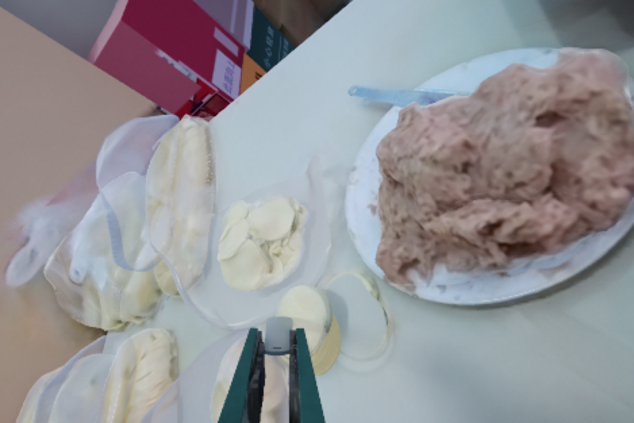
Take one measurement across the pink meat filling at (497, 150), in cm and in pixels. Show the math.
Physical span ≈ 12.7 cm
Endpoints: (478, 86), (530, 260)
Span in pixels = √((530 − 478)² + (260 − 86)²) = 182 px
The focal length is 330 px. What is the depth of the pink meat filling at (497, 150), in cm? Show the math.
Depth = focal length × physical span / span in pixels = 330 × 12.7 / 182 = 23.0 cm
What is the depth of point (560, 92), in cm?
19.4
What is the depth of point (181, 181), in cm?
59.6
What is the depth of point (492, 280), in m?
0.237
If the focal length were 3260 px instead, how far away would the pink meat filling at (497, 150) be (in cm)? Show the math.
Depth = focal length × physical span / span in pixels = 3260 × 12.7 / 182 = 227.5 cm
